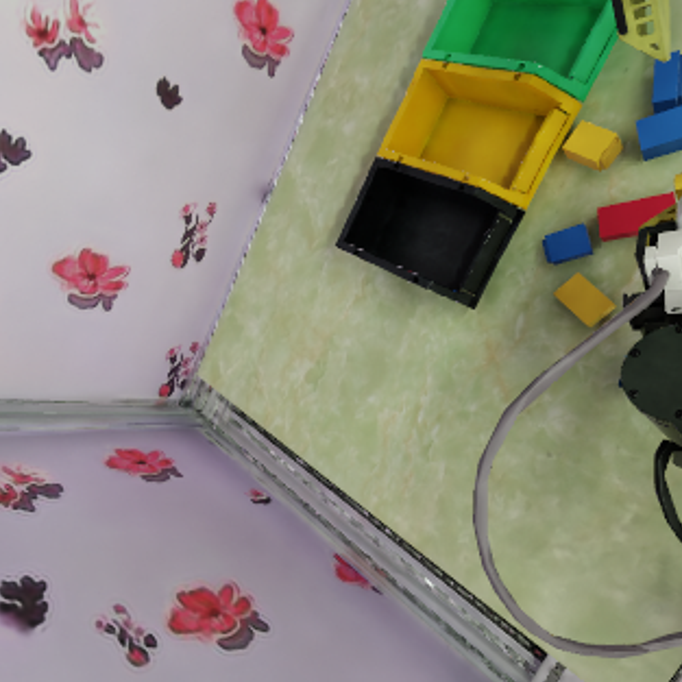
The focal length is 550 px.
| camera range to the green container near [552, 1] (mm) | 680 |
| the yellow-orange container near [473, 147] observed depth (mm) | 714 |
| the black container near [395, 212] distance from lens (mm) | 759 |
